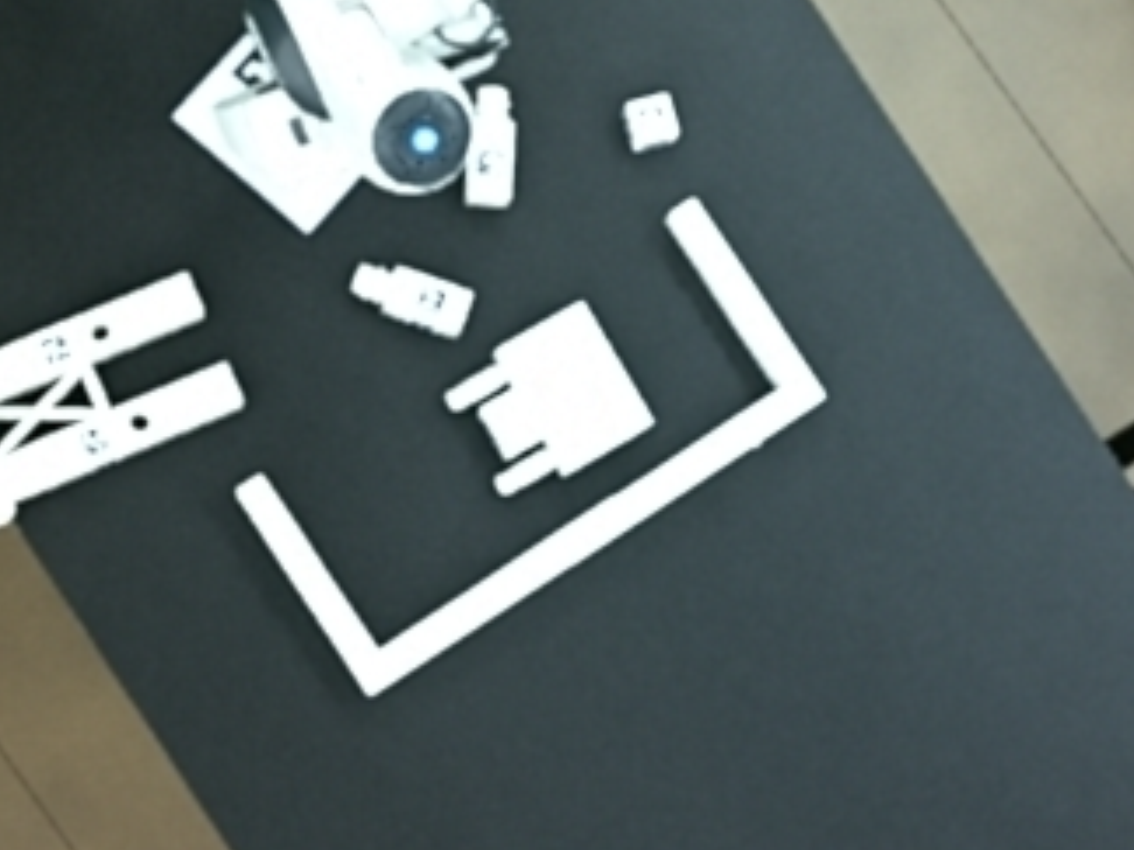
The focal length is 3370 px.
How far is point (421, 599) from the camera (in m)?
2.416
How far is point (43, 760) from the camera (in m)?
3.084
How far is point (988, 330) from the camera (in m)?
2.497
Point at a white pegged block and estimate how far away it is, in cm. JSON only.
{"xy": [565, 386], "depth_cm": 241.5}
